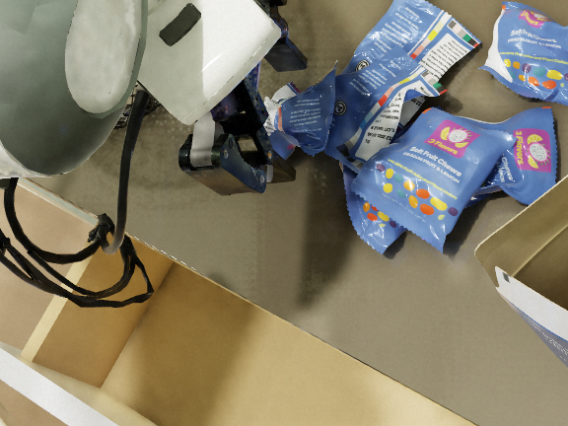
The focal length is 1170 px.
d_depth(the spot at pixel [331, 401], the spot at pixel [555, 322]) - 45 centimeters
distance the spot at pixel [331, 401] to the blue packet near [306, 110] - 26 centimeters
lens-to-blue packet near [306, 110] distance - 74 centimeters
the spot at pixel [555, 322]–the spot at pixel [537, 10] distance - 34 centimeters
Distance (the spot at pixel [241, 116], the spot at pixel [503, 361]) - 21 centimeters
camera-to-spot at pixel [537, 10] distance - 73 centimeters
